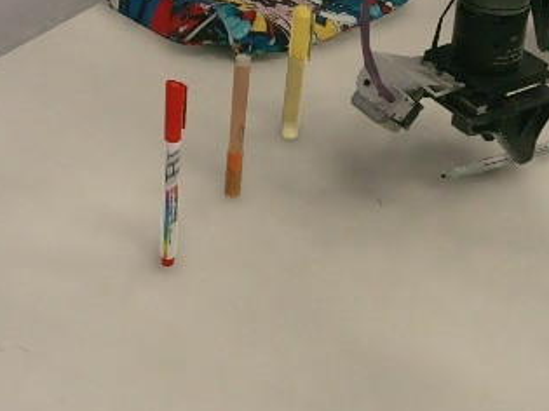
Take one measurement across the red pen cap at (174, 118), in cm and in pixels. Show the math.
Actual size ≈ 4.1 cm
Endpoints: (173, 142), (177, 80)
Size in pixels = √((177 - 173)² + (142 - 80)²) = 62 px
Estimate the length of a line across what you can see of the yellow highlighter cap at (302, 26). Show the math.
Actual size ≈ 4.3 cm
Endpoints: (298, 58), (305, 7)
Size in pixels = √((305 - 298)² + (58 - 7)²) = 51 px
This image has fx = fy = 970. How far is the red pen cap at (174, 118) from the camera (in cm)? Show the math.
Distance = focal length × actual size / size in pixels = 970 × 4.1 / 62 = 64.1 cm
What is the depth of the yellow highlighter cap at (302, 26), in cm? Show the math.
Distance = focal length × actual size / size in pixels = 970 × 4.3 / 51 = 81.8 cm
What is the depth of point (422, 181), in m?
0.821
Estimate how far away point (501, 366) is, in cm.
63.4
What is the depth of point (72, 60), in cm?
92.6
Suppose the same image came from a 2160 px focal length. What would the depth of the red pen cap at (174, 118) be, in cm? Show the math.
Distance = focal length × actual size / size in pixels = 2160 × 4.1 / 62 = 142.8 cm
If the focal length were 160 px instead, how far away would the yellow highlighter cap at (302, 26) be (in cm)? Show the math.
Distance = focal length × actual size / size in pixels = 160 × 4.3 / 51 = 13.5 cm
